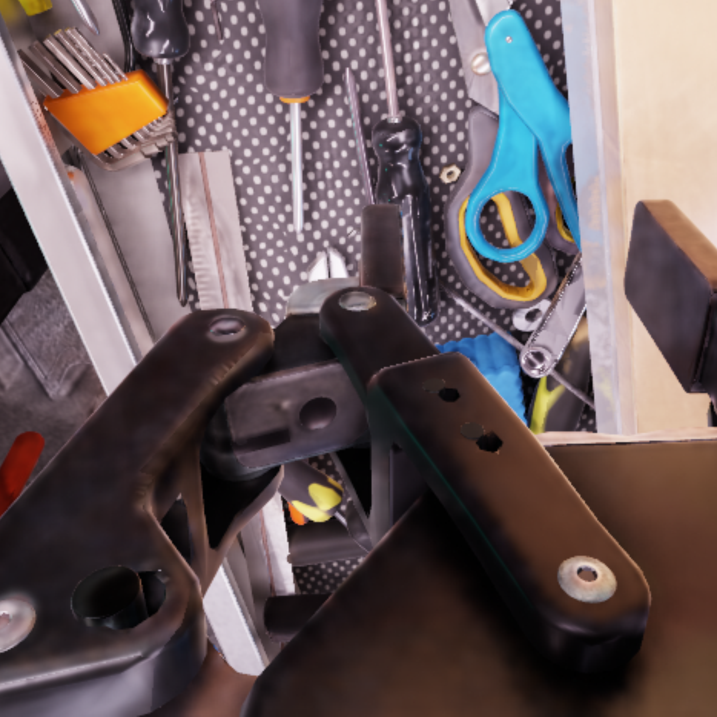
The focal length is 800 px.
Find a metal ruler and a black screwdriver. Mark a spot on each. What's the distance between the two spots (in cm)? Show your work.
Metal ruler: pixel (212, 283), depth ≈ 36.5 cm
Black screwdriver: pixel (401, 161), depth ≈ 32.8 cm
Difference across the image ≈ 10.0 cm
Depth difference = 36.5 − 32.8 = 3.7 cm
Total distance = √(difference across the image² + depth difference²) = √(10.0² + 3.7²) = 10.7 cm
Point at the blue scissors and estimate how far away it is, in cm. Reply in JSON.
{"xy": [518, 65], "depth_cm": 31.5}
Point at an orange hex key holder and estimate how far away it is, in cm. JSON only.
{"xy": [138, 95], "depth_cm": 30.9}
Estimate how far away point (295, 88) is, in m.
0.309
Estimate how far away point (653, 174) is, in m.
0.230
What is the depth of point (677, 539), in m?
0.080
